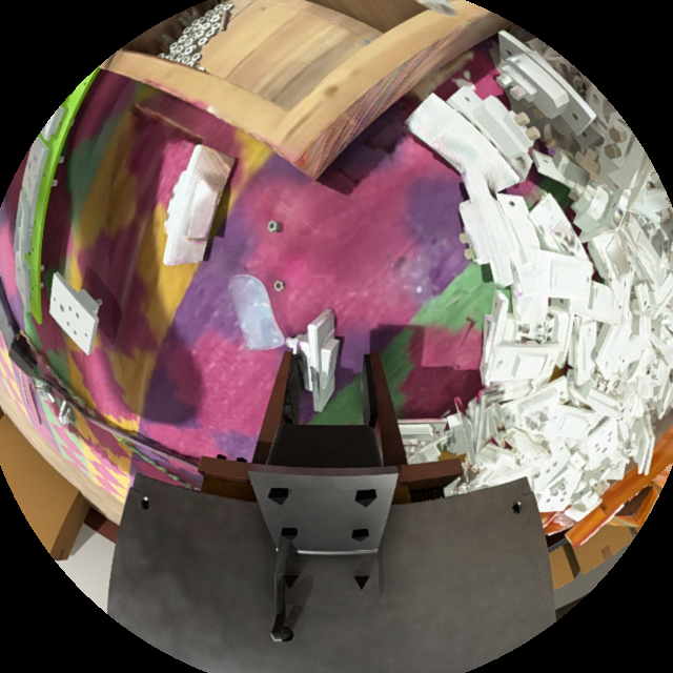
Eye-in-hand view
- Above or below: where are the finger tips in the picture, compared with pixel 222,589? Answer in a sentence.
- The finger tips appear above pixel 222,589 in the picture.
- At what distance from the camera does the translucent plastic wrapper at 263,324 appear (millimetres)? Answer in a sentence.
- It's roughly 131 millimetres from the lens.
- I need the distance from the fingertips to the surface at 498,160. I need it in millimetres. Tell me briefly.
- 133 millimetres from the fingertips.
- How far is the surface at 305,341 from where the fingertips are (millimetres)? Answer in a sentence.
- I'd put it at 21 millimetres.
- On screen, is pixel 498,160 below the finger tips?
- No.
